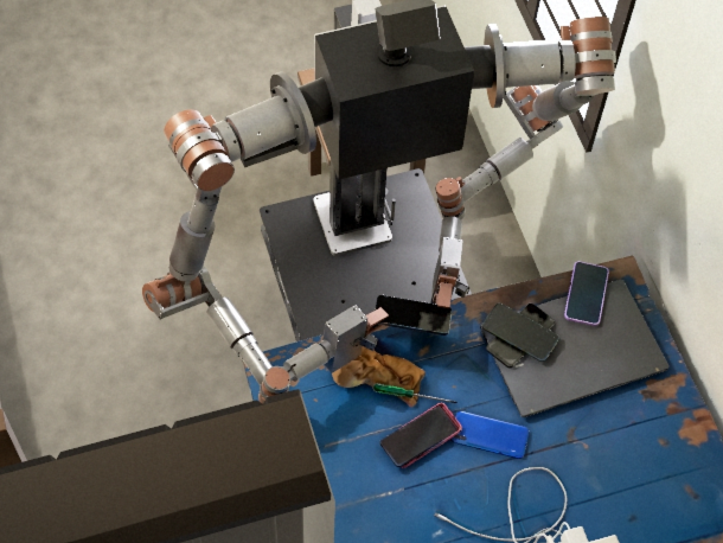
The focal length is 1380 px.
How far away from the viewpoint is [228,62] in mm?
4506

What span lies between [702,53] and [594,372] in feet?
2.521

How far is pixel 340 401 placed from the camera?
3.077m

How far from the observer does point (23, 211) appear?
4.197 metres

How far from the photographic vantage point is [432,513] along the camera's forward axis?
2951 mm

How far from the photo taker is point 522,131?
3.969 metres

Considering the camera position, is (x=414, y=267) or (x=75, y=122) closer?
(x=414, y=267)

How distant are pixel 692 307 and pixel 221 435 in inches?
67.46

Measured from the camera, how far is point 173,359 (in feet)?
12.995

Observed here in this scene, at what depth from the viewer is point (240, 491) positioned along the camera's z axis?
163.4 centimetres

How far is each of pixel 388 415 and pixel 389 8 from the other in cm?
92.4

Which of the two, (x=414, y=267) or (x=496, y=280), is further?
(x=496, y=280)

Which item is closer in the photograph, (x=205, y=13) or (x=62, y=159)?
(x=62, y=159)

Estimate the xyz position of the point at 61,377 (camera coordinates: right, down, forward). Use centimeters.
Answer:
(-85.1, 30.0, 392.3)

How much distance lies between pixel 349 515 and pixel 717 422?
881 mm

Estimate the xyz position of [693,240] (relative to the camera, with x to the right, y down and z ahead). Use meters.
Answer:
(0.723, -0.068, 3.010)

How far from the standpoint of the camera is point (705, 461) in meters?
3.029
